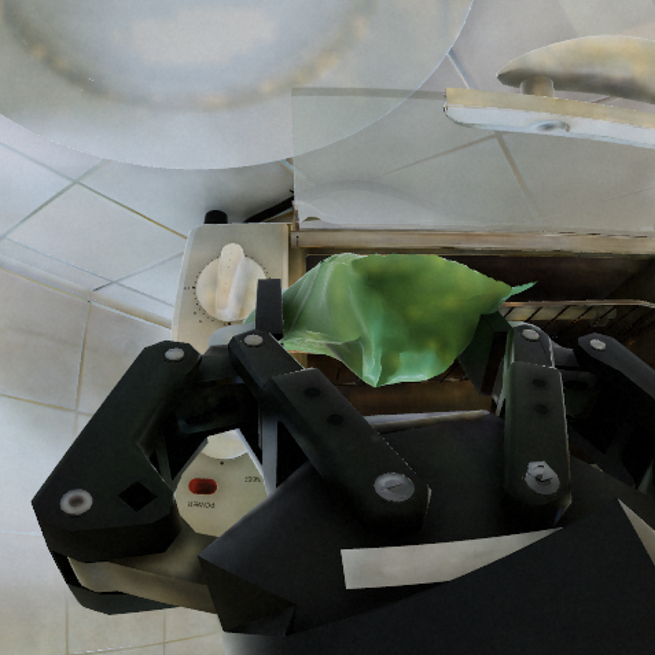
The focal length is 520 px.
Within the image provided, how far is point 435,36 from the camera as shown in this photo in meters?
0.172

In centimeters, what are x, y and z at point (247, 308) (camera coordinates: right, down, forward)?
(-4.3, -1.0, 27.9)

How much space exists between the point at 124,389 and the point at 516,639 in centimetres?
8.7

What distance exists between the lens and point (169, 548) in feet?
0.255

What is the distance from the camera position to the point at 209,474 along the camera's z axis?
0.831 ft

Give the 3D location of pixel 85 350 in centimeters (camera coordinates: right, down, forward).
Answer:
(-21.7, 2.3, 43.5)

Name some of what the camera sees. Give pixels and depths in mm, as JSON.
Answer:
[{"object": "green packet", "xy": [370, 320], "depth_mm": 140}, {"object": "oven rack", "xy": [576, 302], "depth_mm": 306}]

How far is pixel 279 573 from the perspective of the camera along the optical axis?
0.224 feet

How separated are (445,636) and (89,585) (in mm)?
64

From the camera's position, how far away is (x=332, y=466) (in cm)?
8.2

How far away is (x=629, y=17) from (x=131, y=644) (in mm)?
581

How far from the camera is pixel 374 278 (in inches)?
5.84

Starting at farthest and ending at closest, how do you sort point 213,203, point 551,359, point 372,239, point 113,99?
1. point 213,203
2. point 372,239
3. point 113,99
4. point 551,359

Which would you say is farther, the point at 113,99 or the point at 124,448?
the point at 113,99

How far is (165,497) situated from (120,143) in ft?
0.655

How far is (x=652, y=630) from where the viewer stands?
1.25 inches

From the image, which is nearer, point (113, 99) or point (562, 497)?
point (562, 497)

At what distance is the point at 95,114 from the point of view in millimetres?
207
